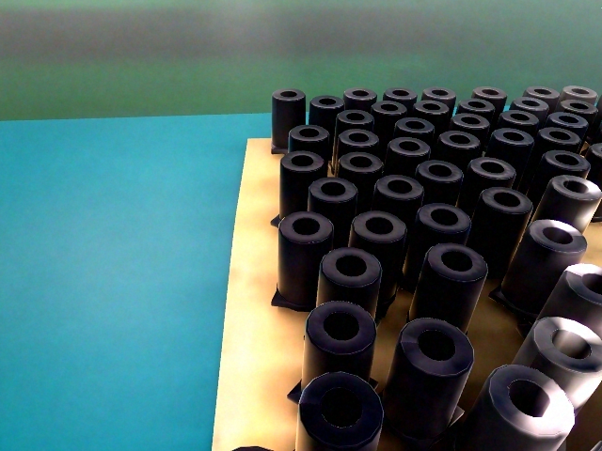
- How far do you reckon the spot at pixel (369, 320) is from the spot at pixel (312, 399)?
(A) 2.8 cm
(B) 1.4 cm
(C) 0.7 cm
- (A) 2.8 cm
- Is the spot at pixel (369, 320) nearer than 19 cm to the camera or not?
(A) No
(B) Yes
- (B) Yes
- Depth reading at the spot at pixel (372, 59)?
(A) 44.6 cm
(B) 77.9 cm
- (A) 44.6 cm
- how far the spot at pixel (377, 218) from the spot at pixel (304, 140)
(A) 6.4 cm
(B) 13.0 cm
(C) 26.5 cm
- (A) 6.4 cm
- Say whether the spot at pixel (304, 140) sits closer to the lens than the spot at pixel (377, 218) does.
(A) Yes
(B) No
- (B) No
- Which of the spot at pixel (116, 258) and the spot at pixel (367, 306) is at the front, depth-wise?
(A) the spot at pixel (367, 306)
(B) the spot at pixel (116, 258)
- (A) the spot at pixel (367, 306)
